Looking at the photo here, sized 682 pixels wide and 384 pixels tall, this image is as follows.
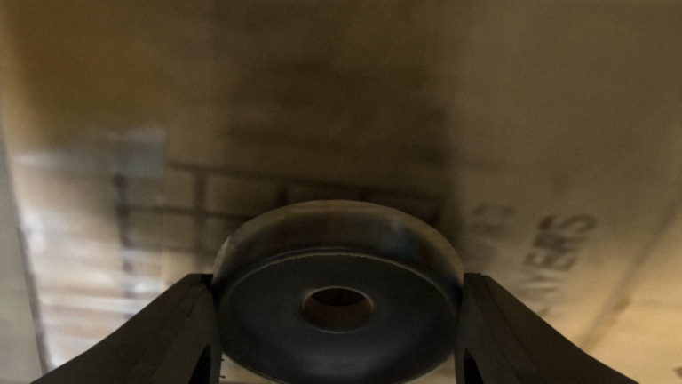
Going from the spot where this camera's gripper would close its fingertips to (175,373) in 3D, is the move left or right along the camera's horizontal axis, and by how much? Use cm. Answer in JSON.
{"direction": "left", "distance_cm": 2.0}

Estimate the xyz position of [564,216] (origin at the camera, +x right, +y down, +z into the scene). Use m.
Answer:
(0.037, 0.004, 0.131)

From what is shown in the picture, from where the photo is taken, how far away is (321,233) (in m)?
0.12

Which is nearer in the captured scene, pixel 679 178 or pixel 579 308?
pixel 679 178

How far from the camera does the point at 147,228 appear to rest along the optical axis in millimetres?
134

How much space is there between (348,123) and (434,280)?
27mm

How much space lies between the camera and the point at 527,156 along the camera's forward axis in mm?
122

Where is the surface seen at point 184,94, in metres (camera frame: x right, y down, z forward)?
(-0.023, -0.014, 0.115)

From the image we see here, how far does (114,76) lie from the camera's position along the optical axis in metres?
0.11

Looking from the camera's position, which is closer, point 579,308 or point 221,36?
point 221,36

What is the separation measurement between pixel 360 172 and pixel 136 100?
0.04m

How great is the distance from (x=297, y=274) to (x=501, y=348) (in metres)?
0.04

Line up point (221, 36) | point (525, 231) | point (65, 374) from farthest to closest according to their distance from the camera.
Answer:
point (525, 231)
point (221, 36)
point (65, 374)

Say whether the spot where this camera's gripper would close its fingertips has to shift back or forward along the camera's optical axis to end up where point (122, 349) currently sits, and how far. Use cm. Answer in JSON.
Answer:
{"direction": "back", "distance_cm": 3.7}

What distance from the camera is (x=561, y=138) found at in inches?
4.69

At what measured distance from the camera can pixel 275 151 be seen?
4.80 inches

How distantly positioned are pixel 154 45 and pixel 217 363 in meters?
0.05

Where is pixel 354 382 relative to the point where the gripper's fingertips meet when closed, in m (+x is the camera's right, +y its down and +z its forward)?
(0.003, 0.016, 0.011)

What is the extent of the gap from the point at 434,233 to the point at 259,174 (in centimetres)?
2.9

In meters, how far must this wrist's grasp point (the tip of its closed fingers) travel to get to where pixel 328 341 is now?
0.01

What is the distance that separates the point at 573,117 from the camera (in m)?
0.12

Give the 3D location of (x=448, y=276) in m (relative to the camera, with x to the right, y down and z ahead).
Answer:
(0.016, 0.013, 0.120)

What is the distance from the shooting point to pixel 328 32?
10.7cm

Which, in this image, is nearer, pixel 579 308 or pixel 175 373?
pixel 175 373

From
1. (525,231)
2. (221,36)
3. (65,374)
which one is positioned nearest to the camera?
(65,374)

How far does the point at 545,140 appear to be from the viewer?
119 millimetres

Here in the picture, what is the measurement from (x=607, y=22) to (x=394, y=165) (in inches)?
1.48
